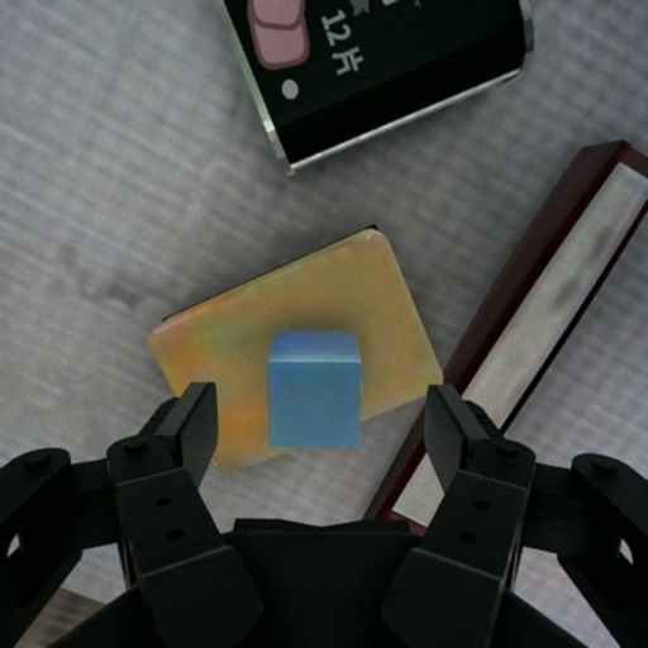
Q1. How far into the scene is pixel x=282, y=214, counting from the camera, in centimeters? Answer in JSON.
A1. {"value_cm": 21.9}

Q2. the depth at the blue cube @ x=330, y=401, in centimeters? Answer in JSON.
A2. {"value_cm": 16.7}

Q3. is pixel x=457, y=41 more distant from the lens than the dark red bar @ x=605, y=211
Answer in JSON.
A3. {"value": false}

Q4. Quick one: pixel x=619, y=609 or pixel x=266, y=625, which is farther out from the camera? Answer in JSON.
A4. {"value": "pixel x=619, y=609"}

Q5. Where along the depth axis is pixel x=627, y=49, counting from the camera, in centimeters? Answer in JSON.
A5. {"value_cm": 20.4}

Q6. From where this photo was taken, how far away is pixel x=149, y=23, in centimeters? Answer in JSON.
A6. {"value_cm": 19.9}

Q7. From this vantage point, how far off is pixel x=519, y=299, in centimeters? Answer in JSON.
A7. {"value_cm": 20.5}

